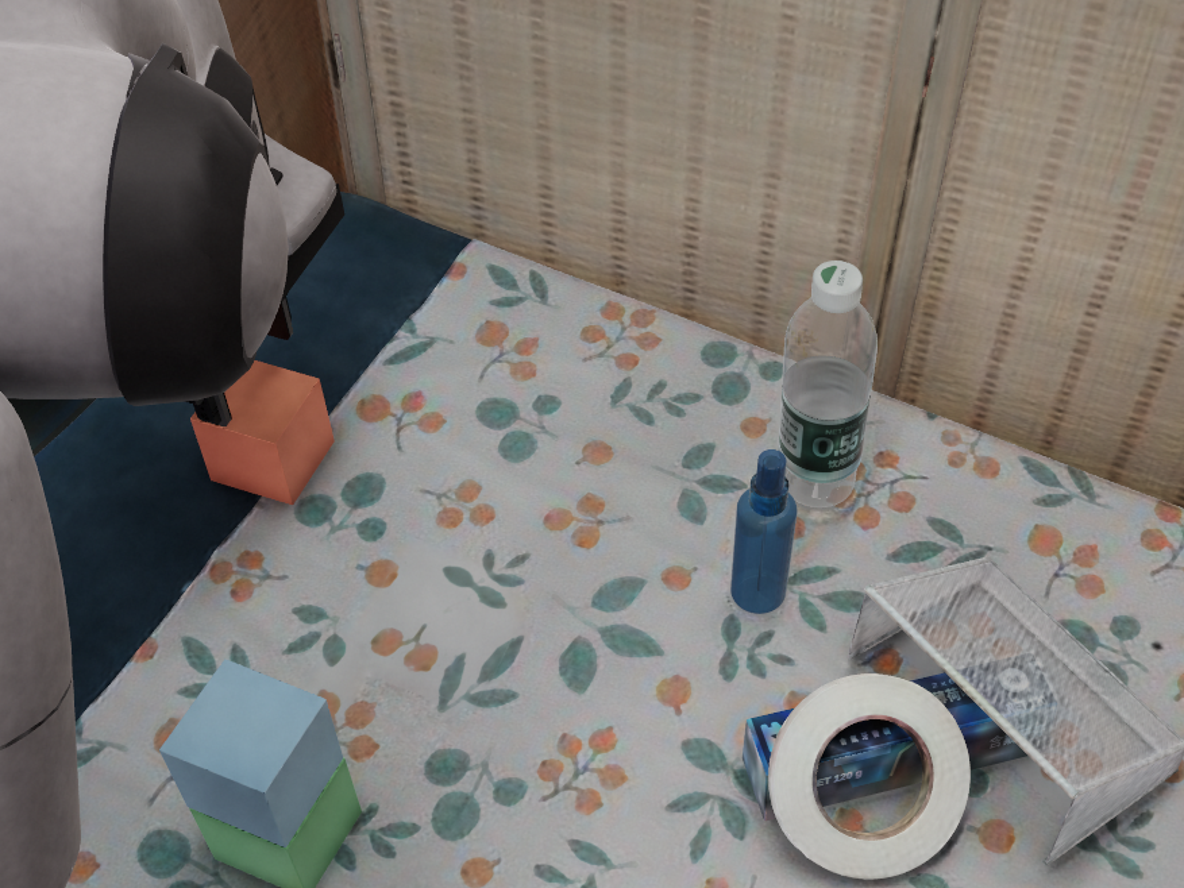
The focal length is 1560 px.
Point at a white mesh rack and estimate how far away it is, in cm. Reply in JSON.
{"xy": [1098, 768], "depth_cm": 98.9}
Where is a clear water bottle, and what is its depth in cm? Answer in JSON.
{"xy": [814, 363], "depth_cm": 105.9}
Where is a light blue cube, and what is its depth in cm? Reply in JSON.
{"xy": [243, 715], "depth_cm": 91.7}
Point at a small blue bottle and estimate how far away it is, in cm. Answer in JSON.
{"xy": [751, 560], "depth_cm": 109.5}
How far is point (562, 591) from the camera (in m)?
1.15
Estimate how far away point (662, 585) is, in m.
1.16
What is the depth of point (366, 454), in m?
1.22
